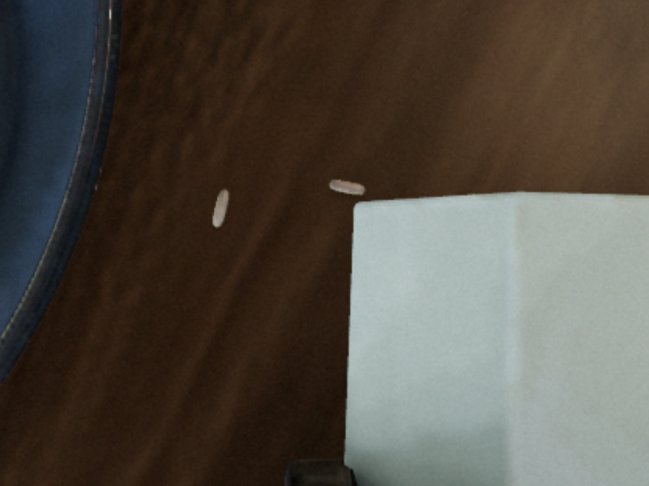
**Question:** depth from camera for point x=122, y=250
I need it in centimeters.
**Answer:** around 26.3 cm

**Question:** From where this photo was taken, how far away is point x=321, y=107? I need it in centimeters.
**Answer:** around 26.1 cm

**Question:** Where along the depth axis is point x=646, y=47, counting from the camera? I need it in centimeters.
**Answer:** around 25.8 cm

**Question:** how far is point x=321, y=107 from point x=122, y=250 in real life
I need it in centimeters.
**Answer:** around 4.3 cm

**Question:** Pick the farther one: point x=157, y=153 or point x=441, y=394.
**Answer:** point x=157, y=153

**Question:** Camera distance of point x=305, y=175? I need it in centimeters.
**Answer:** around 26.1 cm

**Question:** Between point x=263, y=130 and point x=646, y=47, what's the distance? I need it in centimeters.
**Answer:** around 6.7 cm

